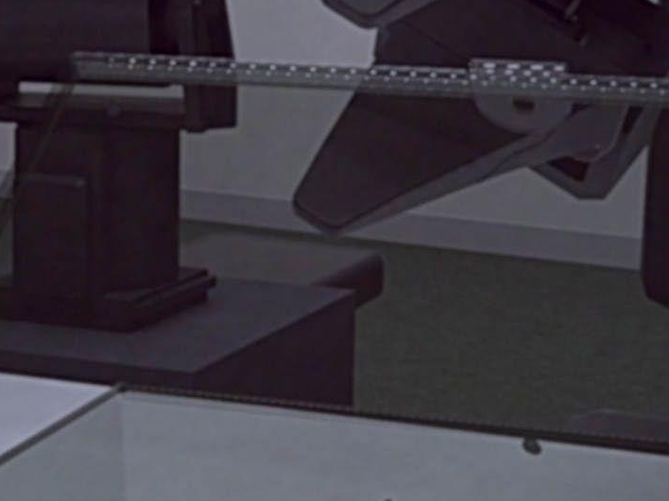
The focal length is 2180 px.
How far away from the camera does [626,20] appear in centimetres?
45.9

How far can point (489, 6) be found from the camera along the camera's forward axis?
437 mm

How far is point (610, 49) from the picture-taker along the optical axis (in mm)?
465

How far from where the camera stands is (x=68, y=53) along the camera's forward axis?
0.70 metres

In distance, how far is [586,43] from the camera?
469mm

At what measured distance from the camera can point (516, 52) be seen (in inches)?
16.93
